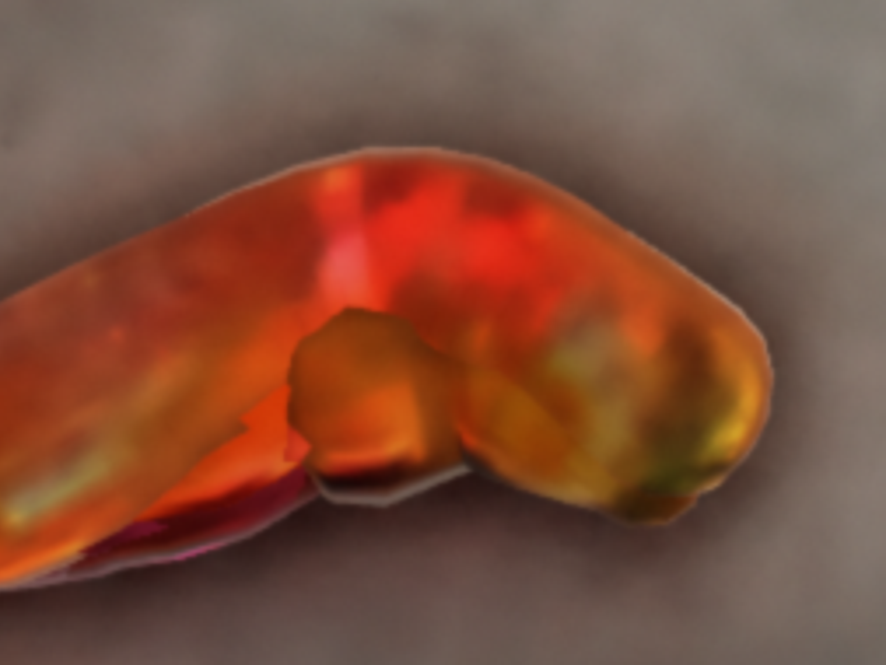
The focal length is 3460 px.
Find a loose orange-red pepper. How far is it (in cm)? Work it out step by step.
Location: (124, 442)
Edges: (215, 199), (251, 534)
Span in pixels = sqrt((251 - 215)^2 + (534 - 199)^2) = 337 px
Actual span: about 3.2 cm
Distance from the camera = focal length * actual span / span in pixels = 3460 * 3.2 / 337 = 32.9 cm
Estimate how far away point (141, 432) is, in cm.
31.6
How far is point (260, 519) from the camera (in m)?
0.326
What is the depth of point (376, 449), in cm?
31.8
